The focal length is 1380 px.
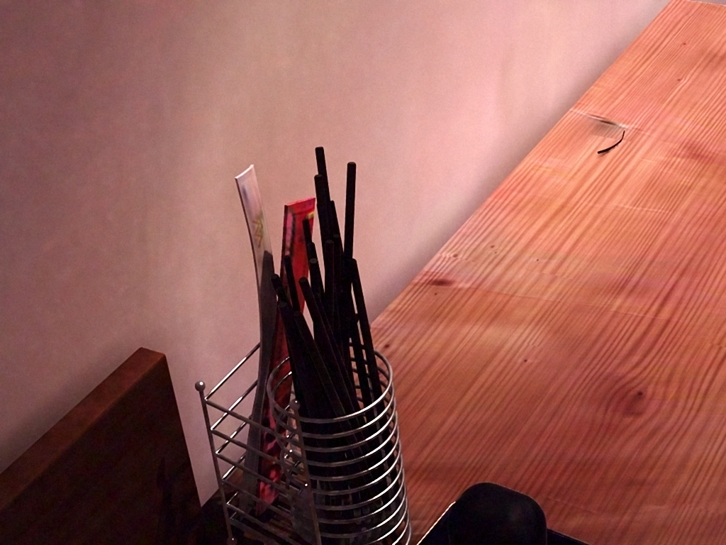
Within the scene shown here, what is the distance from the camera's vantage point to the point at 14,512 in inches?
31.18

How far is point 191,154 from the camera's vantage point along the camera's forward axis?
3.079ft

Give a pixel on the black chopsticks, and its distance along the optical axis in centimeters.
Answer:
[327,371], 80.7 centimeters

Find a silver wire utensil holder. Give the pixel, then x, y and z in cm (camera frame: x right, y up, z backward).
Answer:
[343, 529], at (-1.3, -16.8, -90.7)

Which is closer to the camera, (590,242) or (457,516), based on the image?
(457,516)

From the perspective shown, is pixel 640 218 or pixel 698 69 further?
pixel 698 69

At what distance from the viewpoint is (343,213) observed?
1.133m

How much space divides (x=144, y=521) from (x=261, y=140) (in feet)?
0.945

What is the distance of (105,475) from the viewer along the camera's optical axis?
0.858 meters

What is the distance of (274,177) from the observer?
1033mm

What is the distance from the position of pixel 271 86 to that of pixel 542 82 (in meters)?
0.496

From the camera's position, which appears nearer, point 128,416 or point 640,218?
point 128,416

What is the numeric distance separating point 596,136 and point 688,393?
412 millimetres

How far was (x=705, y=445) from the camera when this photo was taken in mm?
999

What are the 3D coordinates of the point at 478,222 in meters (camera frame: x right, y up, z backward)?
(0.107, 0.046, -1.281)

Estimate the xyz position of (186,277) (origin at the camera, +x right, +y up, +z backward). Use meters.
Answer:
(-0.123, -0.003, -0.964)

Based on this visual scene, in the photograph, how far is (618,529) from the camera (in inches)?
37.00

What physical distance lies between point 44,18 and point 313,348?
0.244m

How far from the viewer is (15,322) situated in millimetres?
825
